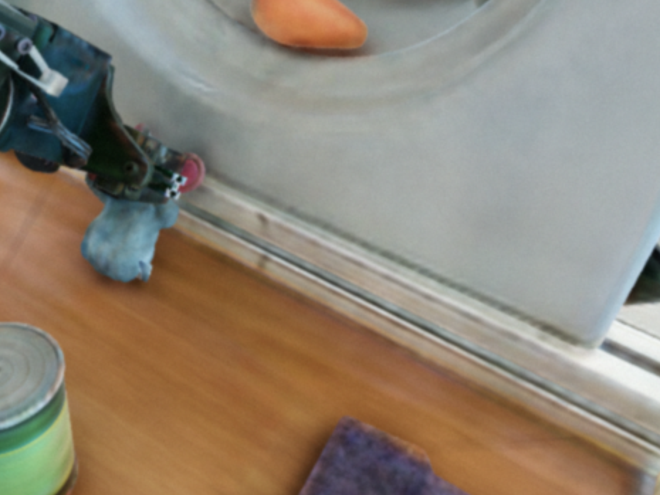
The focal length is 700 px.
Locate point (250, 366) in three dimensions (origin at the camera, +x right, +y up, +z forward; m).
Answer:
(-0.035, -0.052, 0.308)

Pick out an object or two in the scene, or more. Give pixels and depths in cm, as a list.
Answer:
- orange carrot toy [293,12]: 31.1 cm

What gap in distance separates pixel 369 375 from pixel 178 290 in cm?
10.1

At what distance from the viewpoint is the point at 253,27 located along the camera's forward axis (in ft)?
1.120

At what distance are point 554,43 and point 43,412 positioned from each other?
0.660ft

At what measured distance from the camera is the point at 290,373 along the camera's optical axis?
308 millimetres

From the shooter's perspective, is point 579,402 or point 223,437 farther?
point 579,402

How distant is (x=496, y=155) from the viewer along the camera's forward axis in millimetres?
263

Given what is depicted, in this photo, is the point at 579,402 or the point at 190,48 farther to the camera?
the point at 190,48

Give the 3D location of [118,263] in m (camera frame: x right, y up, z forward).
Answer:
(-0.099, -0.007, 0.324)

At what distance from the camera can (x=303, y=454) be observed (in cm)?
27.8

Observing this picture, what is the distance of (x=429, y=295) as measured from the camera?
1.000 feet

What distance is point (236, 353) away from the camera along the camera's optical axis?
1.024 ft

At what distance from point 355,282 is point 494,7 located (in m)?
0.132

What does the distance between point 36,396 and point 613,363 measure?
216mm

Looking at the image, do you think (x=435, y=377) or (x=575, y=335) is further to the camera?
(x=435, y=377)

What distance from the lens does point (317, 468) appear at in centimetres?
26.2

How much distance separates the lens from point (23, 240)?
0.348 m
